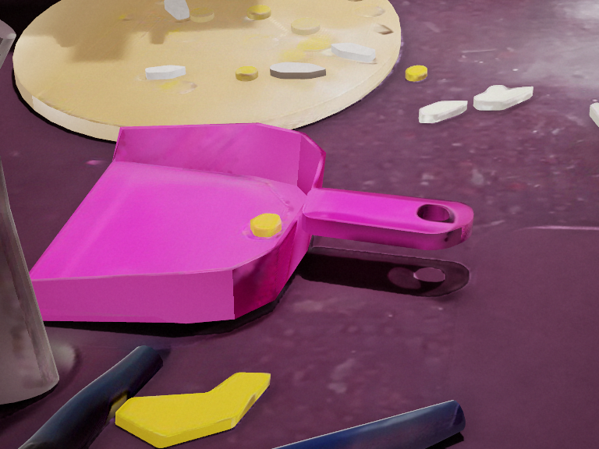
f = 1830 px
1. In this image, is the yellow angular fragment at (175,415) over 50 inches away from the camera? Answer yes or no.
No
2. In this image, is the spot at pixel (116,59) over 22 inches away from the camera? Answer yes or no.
Yes
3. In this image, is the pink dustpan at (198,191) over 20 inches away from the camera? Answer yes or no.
Yes
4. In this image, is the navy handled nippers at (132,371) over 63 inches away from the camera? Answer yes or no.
No
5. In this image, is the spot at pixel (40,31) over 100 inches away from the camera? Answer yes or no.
No
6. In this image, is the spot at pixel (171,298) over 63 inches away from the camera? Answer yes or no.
No
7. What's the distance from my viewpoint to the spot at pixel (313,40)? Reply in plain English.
The photo places the spot at pixel (313,40) at a depth of 38.0 inches.
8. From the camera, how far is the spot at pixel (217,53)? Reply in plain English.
Along the camera's viewing axis, the spot at pixel (217,53) is 37.8 inches out.
